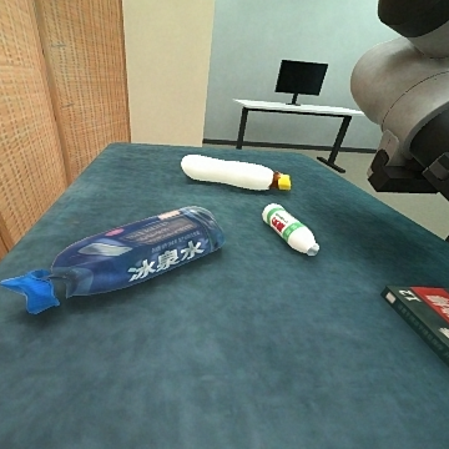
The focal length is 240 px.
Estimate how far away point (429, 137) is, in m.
0.260
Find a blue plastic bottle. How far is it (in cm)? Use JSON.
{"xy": [92, 270], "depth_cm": 24.1}
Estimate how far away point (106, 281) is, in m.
0.244
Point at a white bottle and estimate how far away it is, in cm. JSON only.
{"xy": [261, 176], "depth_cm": 52.6}
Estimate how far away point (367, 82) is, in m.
0.335
